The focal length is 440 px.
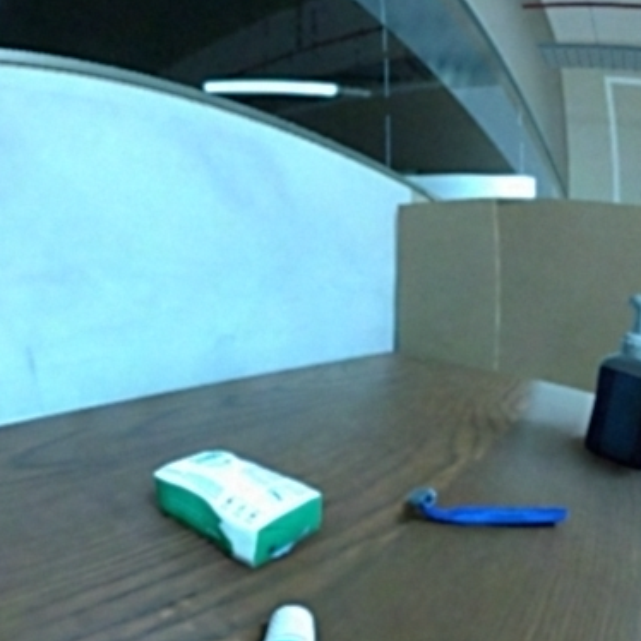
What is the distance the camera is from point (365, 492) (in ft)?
0.946

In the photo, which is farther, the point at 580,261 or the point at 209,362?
the point at 580,261

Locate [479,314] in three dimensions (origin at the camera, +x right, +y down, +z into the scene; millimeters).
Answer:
(319, -21, 857)

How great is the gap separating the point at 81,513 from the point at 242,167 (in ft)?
1.596

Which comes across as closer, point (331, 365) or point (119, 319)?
point (119, 319)

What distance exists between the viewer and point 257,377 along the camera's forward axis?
0.614 metres

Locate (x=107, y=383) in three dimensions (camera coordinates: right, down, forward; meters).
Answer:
(-0.233, 0.063, 0.441)

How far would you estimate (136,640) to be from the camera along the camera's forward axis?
0.425 feet

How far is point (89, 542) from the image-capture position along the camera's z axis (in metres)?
0.190

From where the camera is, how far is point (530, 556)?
0.707 ft

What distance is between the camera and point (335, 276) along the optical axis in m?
0.772

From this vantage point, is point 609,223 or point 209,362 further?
point 609,223

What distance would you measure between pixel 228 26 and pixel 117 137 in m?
0.303

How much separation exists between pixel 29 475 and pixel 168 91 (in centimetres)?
44.6

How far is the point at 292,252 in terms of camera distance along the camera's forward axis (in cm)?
67.5

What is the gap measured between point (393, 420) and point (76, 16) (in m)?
0.598

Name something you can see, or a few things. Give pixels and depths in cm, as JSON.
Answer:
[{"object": "blue disposable razor", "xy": [468, 515], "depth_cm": 24.9}, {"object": "pump bottle", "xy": [636, 417], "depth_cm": 35.7}]

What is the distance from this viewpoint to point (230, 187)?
22.20 inches
